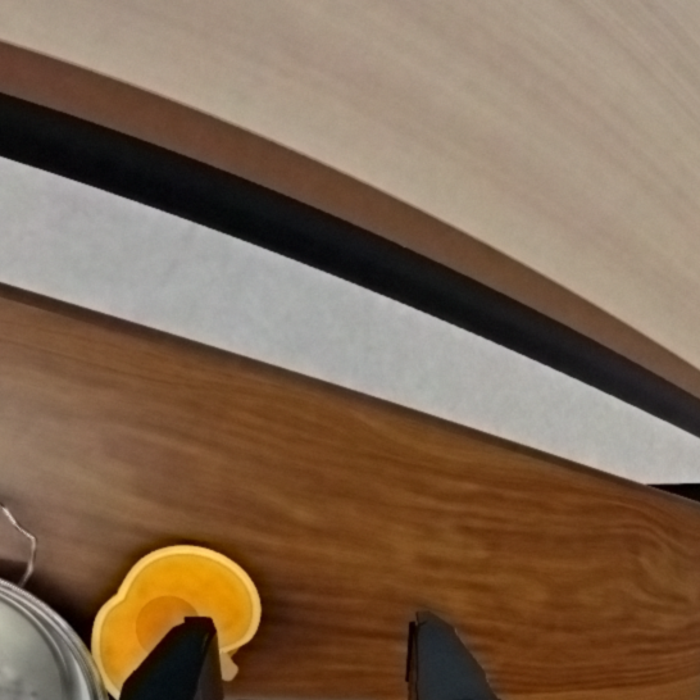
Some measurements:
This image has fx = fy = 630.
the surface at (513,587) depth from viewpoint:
29.1 cm
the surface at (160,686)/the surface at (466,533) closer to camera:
the surface at (160,686)
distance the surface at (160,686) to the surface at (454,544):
18.6 cm
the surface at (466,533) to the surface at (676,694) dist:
25.9 cm
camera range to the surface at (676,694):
36.5 cm
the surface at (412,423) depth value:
27.3 cm
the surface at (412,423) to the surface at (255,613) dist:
11.5 cm
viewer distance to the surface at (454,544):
27.5 cm
